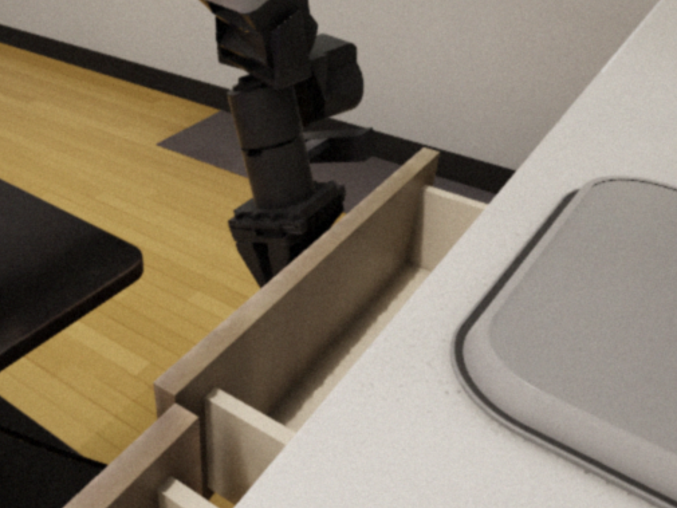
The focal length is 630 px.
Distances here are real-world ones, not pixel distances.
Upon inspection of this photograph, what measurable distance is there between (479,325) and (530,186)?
222 mm

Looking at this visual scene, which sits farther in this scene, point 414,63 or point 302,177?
point 414,63

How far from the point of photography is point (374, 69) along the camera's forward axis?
2330mm

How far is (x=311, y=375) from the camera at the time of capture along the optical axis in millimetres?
574

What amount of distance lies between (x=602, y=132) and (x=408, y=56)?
168.6 cm

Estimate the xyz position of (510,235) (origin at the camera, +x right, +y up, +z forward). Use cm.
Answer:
(12.2, 1.3, 49.0)

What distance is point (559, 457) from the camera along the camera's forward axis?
12.80 inches

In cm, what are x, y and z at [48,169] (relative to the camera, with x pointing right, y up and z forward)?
(-105.7, 31.0, 219.3)

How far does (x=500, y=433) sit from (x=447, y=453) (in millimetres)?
33

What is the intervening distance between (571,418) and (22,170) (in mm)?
2267

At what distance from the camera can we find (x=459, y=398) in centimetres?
34.9

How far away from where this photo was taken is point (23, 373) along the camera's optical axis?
55.05 inches

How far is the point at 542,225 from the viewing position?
493mm

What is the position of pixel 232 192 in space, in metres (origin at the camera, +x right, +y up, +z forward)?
(-0.373, 0.213, 2.176)

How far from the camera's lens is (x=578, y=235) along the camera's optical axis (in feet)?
1.506

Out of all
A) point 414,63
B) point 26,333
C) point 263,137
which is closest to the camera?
point 26,333

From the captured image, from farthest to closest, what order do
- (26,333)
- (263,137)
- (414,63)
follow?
(414,63) → (263,137) → (26,333)

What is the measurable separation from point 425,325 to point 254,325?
0.122 m

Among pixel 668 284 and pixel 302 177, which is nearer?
pixel 668 284

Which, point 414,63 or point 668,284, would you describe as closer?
point 668,284

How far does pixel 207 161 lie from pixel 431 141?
2.672ft

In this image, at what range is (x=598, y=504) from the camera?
30.6 cm

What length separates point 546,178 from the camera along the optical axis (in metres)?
0.569
